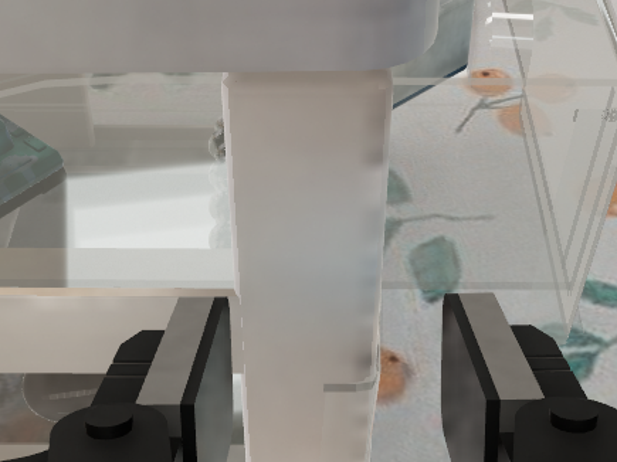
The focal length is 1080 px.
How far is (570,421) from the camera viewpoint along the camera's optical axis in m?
0.110

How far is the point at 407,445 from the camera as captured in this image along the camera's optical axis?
336mm

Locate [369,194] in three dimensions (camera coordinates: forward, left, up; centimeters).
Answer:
(17.0, -1.0, 0.6)

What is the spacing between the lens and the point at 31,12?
0.144 metres

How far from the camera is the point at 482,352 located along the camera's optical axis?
132mm

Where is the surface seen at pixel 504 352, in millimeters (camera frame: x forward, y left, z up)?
(132, -24, -15)

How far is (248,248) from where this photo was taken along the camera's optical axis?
7.01 inches

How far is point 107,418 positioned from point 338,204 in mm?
69

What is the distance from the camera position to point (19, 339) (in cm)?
19.4

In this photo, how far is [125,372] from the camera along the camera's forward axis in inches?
5.43

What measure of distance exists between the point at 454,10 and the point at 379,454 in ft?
0.510

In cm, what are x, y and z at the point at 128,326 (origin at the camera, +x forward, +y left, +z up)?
(19.2, 3.2, -1.7)

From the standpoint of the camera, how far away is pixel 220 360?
5.71 inches

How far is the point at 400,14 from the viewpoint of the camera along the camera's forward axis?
5.76 inches
